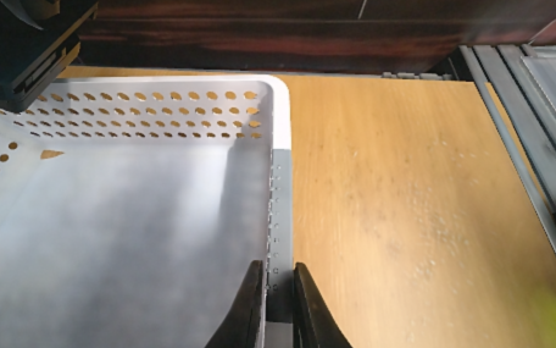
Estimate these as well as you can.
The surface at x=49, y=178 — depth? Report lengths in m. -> 0.19m
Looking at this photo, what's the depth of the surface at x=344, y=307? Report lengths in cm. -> 16cm
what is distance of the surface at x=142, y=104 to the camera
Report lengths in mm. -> 159mm
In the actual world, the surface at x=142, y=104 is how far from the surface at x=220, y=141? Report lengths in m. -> 0.07m
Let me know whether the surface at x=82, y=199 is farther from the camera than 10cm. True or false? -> True
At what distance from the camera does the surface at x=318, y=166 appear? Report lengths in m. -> 0.21m
